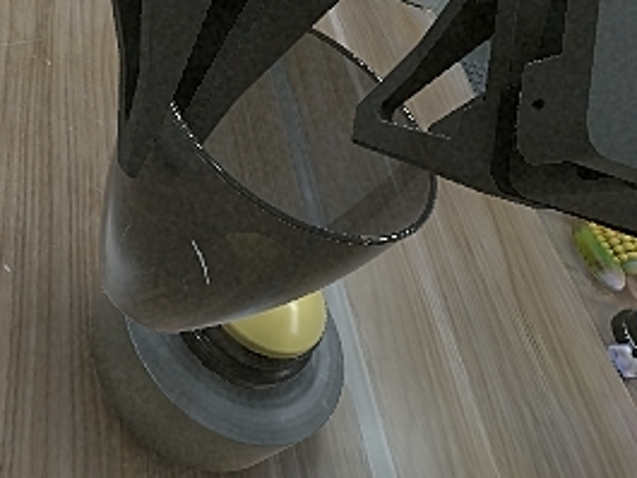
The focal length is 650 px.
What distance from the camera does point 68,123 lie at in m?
0.44

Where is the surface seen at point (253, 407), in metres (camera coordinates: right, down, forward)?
(-0.037, 0.086, 0.343)

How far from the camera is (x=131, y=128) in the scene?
17.5cm

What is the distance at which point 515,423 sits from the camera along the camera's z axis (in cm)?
54.2

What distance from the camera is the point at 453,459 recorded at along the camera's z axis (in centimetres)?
48.4

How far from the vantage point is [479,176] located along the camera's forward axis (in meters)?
0.17

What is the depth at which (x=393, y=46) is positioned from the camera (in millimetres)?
799

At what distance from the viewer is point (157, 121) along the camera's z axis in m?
0.17

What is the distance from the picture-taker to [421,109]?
0.75 meters

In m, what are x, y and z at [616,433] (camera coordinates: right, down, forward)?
(0.199, 0.144, 0.605)

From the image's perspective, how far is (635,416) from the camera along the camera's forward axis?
63.3cm
